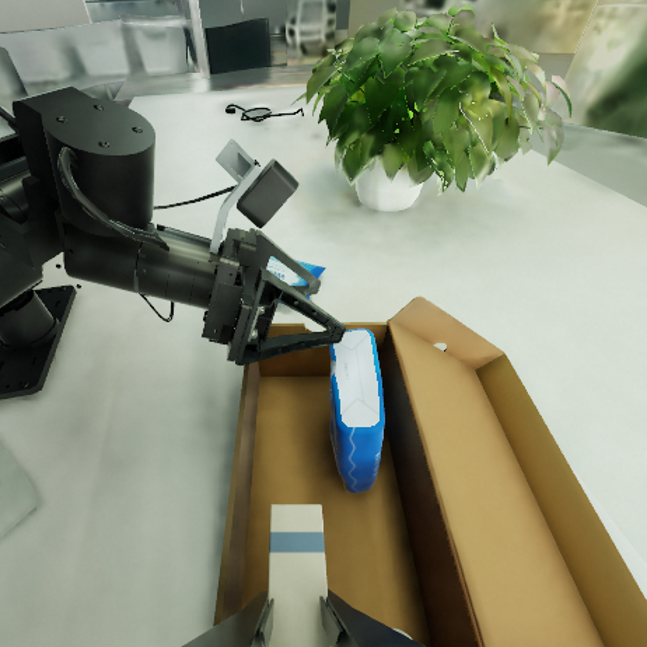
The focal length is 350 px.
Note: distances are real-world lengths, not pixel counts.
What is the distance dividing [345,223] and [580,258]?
0.403 metres

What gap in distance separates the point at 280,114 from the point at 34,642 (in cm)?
137.2

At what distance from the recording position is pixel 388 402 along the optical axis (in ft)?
1.227

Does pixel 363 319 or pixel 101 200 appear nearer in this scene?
pixel 101 200

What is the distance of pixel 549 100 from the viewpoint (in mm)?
652

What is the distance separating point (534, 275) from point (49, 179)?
25.29 inches

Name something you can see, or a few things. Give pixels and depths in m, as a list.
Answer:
- green plant [454,115]: 0.506 m

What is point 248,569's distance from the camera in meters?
0.288

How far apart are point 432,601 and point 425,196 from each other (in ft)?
2.369

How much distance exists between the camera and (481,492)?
0.960 ft

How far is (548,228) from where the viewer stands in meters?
0.704

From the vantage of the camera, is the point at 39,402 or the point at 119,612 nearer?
the point at 119,612

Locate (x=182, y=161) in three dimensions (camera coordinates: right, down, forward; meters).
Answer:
(-0.392, -0.445, 0.902)

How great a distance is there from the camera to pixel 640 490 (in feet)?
1.198

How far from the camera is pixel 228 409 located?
0.391 meters

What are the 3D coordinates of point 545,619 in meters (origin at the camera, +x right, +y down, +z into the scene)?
(0.142, 0.194, 0.251)

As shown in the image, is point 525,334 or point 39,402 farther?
point 525,334

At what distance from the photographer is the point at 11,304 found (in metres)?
0.379
